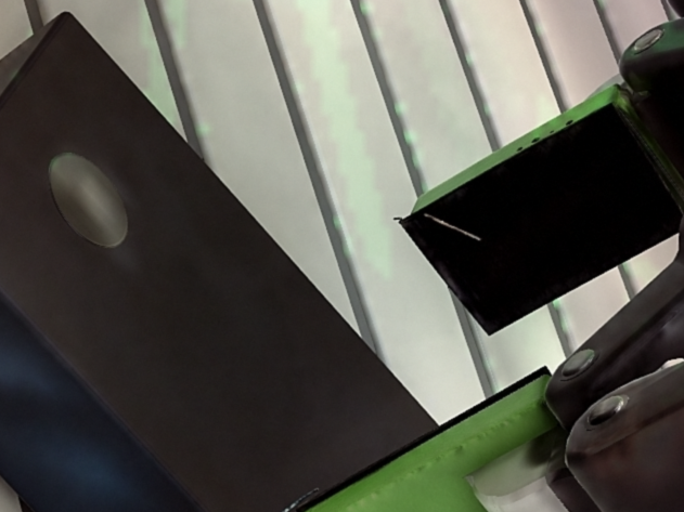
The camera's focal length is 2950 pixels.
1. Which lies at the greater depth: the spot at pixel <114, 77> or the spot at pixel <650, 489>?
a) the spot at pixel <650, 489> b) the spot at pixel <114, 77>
b
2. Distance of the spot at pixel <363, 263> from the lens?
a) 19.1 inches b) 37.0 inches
a
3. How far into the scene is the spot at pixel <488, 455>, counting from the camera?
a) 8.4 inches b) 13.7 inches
b
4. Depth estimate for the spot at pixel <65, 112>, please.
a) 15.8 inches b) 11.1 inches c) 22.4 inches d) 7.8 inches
a
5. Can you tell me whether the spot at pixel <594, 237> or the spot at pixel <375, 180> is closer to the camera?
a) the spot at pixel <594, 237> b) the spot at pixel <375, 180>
a
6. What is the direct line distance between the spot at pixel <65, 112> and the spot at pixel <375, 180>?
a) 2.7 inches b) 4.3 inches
b
